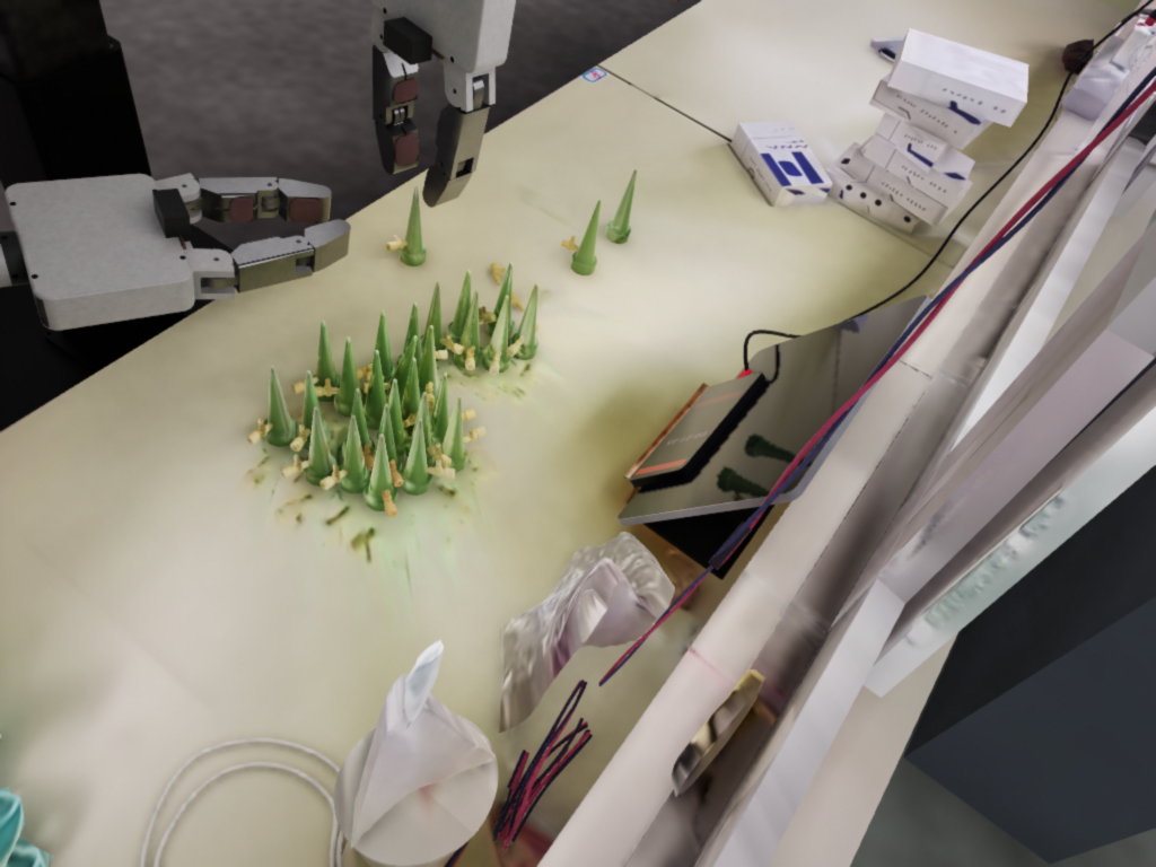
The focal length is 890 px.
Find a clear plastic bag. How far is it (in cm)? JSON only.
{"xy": [606, 595], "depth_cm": 65.2}
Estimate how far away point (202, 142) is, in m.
2.17
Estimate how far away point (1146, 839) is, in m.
1.55
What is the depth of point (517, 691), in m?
0.70
